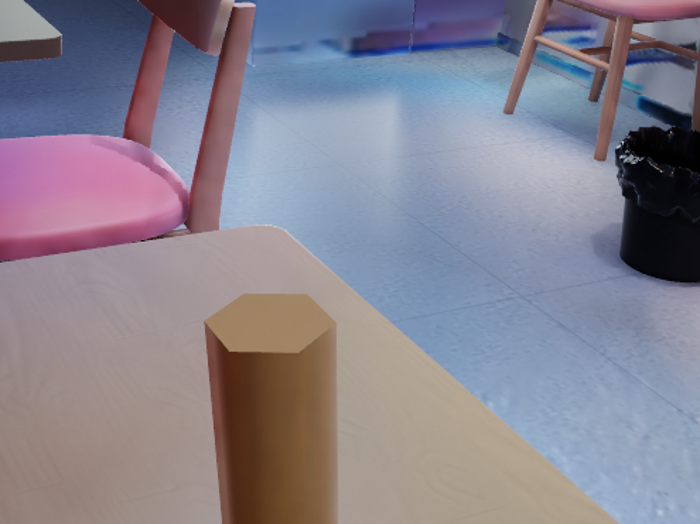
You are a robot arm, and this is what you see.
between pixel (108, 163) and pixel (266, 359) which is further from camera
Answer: pixel (108, 163)
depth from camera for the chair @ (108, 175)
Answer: 1.74 m
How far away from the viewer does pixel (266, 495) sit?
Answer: 0.07 m
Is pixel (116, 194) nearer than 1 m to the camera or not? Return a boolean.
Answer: false
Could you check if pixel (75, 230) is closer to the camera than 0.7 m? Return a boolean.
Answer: false
